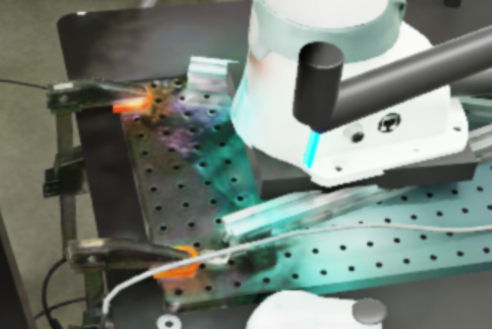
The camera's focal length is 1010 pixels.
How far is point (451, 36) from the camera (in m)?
1.155
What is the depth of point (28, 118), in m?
2.227
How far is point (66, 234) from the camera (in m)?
1.116
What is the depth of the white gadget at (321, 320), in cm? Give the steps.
True size ≈ 10.9 cm
Endpoints: (248, 320), (383, 320)
Size in the image = 383 − 248 = 135 px
Distance from the camera = focal length × true size ÷ size in the image = 1010 × 10.9 ÷ 135 = 81.5 cm
